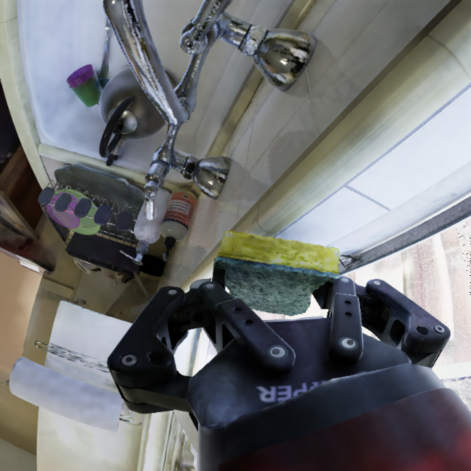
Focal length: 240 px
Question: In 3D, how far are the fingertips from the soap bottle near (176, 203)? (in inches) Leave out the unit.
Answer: 17.4

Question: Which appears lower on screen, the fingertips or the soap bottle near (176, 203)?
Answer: the fingertips

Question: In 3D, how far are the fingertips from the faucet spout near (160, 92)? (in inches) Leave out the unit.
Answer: 6.7

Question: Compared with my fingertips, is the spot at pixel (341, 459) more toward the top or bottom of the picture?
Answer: bottom

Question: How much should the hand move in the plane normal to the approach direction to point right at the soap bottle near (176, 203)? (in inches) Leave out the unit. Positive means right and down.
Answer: (-5.7, 0.9)

